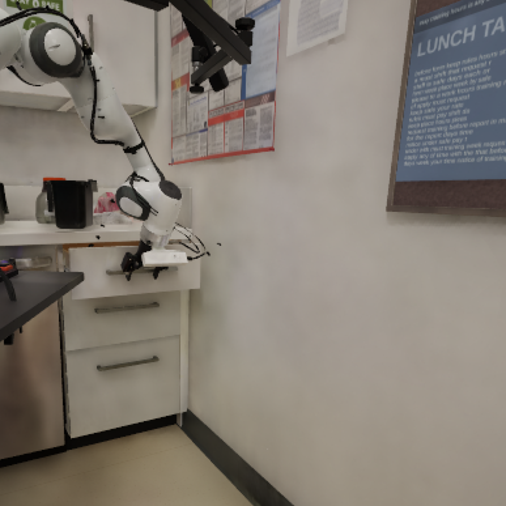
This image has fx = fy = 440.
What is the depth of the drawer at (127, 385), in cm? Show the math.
Actual size ≈ 44.4 cm
Opposite edges: (68, 394), (179, 378)
Size in pixels = √((179 - 68)² + (394 - 378)²) = 112 px
Depth = focal length · actual size / size in pixels = 440 · 44.4 / 112 = 174.4 cm
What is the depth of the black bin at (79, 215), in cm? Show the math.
Actual size ≈ 16.1 cm
Opposite edges: (73, 180), (75, 228)
Size in pixels = √((75 - 73)² + (228 - 180)²) = 48 px
Depth = focal length · actual size / size in pixels = 440 · 16.1 / 48 = 147.6 cm
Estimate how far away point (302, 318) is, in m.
1.143
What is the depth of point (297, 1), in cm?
104.3
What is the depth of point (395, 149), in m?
0.837
